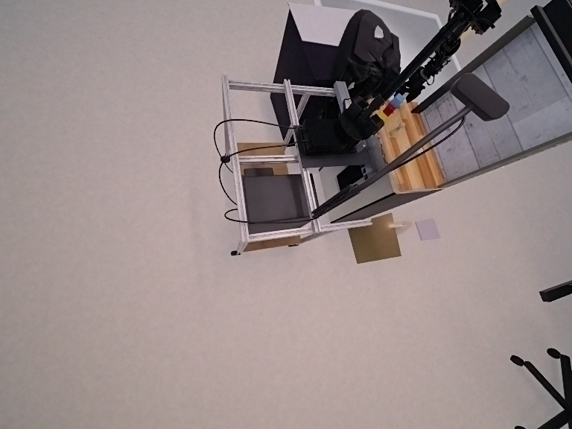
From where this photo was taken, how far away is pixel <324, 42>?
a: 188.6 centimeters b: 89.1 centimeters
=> b
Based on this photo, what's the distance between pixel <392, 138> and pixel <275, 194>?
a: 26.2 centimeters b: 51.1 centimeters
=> b
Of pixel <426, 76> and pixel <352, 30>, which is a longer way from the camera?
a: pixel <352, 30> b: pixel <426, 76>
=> a
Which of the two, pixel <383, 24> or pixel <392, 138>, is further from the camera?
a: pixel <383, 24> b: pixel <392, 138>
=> a
